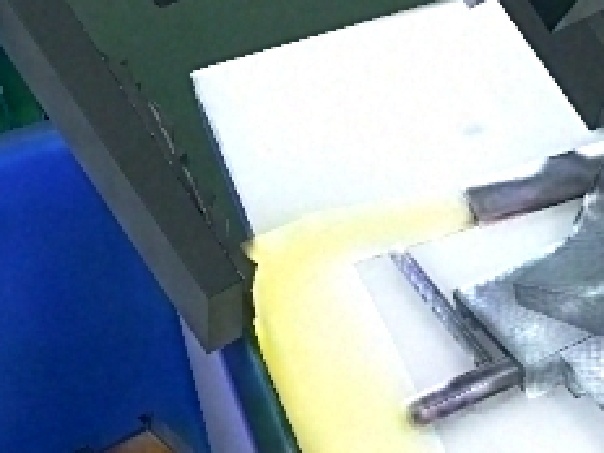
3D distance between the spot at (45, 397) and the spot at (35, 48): 59.2 cm
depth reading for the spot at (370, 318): 57.3 cm
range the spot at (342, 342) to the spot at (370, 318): 1.2 cm
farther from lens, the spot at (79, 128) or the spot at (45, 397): the spot at (45, 397)
